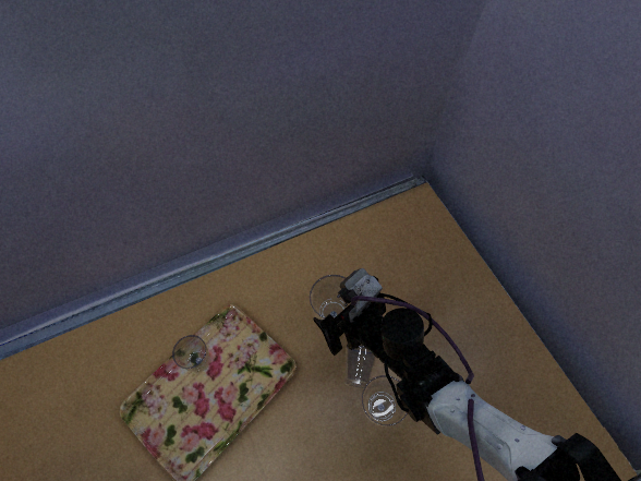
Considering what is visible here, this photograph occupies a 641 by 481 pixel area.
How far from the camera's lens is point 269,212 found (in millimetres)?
1038

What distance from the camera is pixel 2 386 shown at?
89.5 centimetres

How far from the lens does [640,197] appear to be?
2.101 feet

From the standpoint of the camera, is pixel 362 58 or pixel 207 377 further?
pixel 207 377

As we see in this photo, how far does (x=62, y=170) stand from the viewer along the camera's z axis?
69.1 cm

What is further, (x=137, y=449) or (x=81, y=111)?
(x=137, y=449)

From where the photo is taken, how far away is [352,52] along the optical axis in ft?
2.450

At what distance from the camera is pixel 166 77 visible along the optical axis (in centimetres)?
63.6

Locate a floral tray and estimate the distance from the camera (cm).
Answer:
(193,406), 86.3 cm

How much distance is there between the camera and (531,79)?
0.749 meters

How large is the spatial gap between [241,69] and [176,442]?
66.7 cm

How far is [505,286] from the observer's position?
3.390 ft

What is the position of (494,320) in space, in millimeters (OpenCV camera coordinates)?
(362, 166, 937)

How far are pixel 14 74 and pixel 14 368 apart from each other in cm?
64.0

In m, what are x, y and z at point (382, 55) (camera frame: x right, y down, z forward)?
(0.106, -0.318, 0.780)

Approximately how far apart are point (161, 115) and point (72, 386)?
0.581 metres

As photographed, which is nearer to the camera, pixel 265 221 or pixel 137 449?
pixel 137 449

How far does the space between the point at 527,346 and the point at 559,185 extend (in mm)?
336

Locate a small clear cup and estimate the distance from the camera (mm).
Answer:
[191, 355], 901 mm
